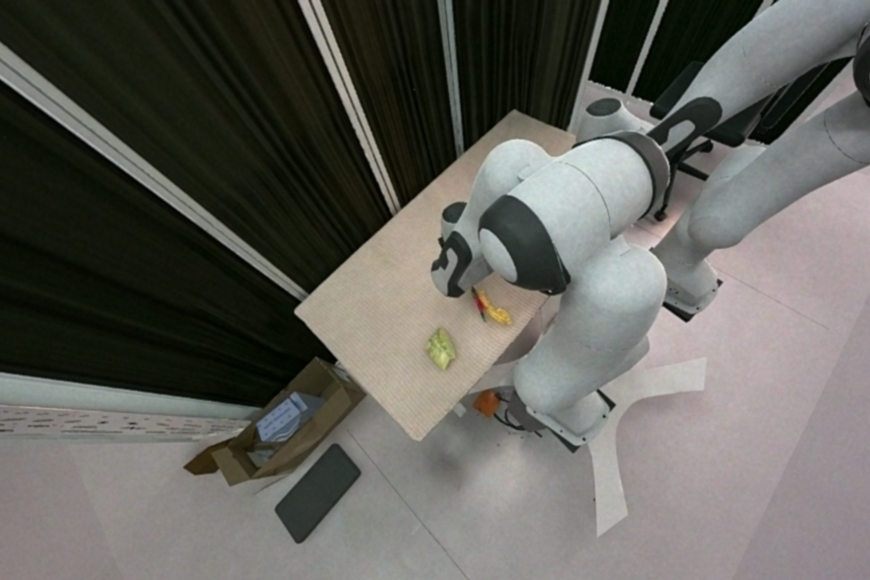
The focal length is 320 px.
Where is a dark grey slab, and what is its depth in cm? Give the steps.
Pixel: (297, 515)
Opposite edges: (301, 478), (332, 507)
Span in pixels = sqrt((332 - 301)^2 + (507 - 478)^2) = 42 px
True span: about 19.6 cm
Distance from the camera = focal length * true span / span in pixels = 320 * 19.6 / 42 = 149.3 cm
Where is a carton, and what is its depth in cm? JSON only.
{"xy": [338, 404], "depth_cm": 137.8}
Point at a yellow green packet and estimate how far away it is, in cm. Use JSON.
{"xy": [444, 348], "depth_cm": 94.6}
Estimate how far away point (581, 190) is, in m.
0.305
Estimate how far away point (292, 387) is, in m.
1.462
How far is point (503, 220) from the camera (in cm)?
30.9
